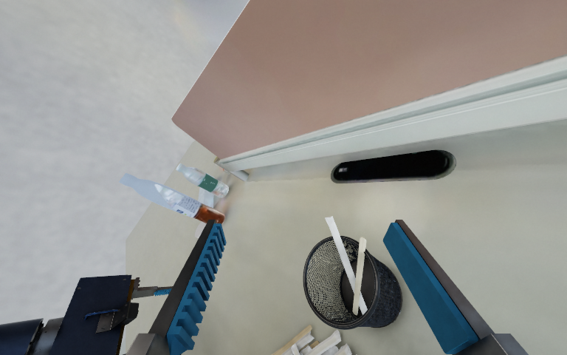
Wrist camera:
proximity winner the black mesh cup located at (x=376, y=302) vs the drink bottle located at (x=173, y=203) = black mesh cup
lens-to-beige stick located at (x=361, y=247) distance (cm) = 19.4
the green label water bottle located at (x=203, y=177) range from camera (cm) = 70.0
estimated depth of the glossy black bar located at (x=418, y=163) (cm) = 29.7
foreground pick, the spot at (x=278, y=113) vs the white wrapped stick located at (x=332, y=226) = white wrapped stick located at (x=332, y=226)
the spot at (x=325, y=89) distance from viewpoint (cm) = 24.0
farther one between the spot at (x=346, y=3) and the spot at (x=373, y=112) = spot at (x=373, y=112)
